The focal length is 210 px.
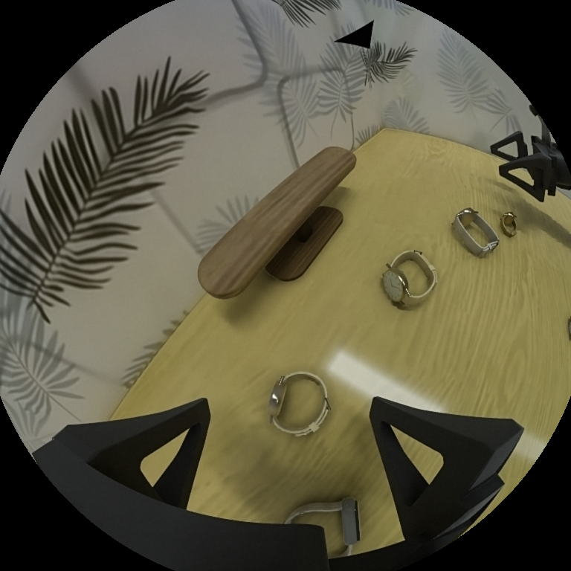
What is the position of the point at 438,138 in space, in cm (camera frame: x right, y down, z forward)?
(40.1, -38.5, 35.4)

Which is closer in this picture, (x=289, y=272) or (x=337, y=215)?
(x=289, y=272)

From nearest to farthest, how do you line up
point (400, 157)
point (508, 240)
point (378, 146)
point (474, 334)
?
point (474, 334) → point (508, 240) → point (400, 157) → point (378, 146)

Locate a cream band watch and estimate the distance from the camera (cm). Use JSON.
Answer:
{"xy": [395, 281], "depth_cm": 17.1}

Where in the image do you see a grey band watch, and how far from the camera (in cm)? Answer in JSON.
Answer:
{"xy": [347, 504], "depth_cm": 8.9}

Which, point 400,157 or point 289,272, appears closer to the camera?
point 289,272

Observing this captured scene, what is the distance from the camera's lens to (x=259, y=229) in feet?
0.626

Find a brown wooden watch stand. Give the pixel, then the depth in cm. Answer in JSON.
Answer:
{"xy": [305, 230], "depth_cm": 24.4}

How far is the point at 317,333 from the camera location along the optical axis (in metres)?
0.193

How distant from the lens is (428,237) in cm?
21.2

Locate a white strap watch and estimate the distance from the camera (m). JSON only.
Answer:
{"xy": [466, 219], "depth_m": 0.187}

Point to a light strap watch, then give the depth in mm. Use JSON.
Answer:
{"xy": [272, 413], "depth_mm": 139}

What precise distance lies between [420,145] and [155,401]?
2.232 ft

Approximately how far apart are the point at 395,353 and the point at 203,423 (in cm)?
15.7

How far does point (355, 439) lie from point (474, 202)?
36.0 centimetres

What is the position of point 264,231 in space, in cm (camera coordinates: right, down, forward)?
(-2.0, -5.0, 19.0)

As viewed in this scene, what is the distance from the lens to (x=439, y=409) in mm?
120

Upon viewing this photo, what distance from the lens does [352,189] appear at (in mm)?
299

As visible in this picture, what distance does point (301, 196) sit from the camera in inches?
8.15

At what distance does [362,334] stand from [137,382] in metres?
0.285

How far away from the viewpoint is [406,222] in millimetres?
234

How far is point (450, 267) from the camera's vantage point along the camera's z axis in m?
0.183
